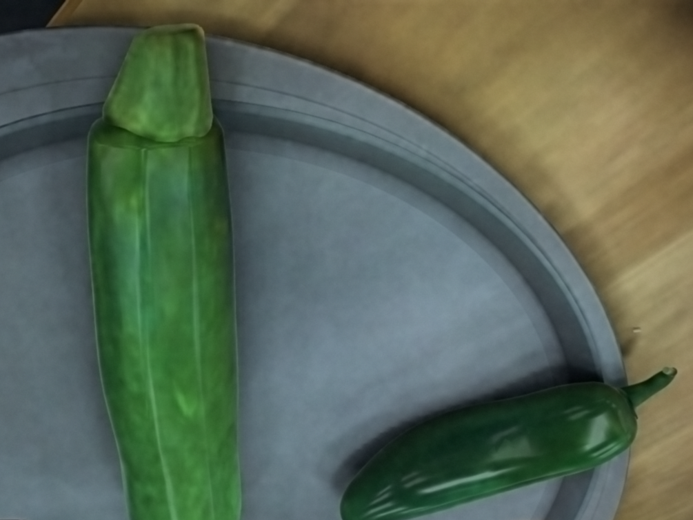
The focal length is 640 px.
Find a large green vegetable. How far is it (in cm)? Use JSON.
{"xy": [161, 150], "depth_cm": 14.2}
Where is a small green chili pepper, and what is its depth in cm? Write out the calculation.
Pixel: (407, 468)
Opposite edges: (345, 489), (637, 406)
Apparent span = sqrt((637 - 345)^2 + (489 - 406)^2) = 304 px
True span ≈ 10.3 cm
Depth = focal length * true span / apparent span = 640 * 10.3 / 304 = 21.7 cm
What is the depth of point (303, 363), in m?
0.226
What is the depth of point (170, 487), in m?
0.202
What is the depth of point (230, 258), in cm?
17.2
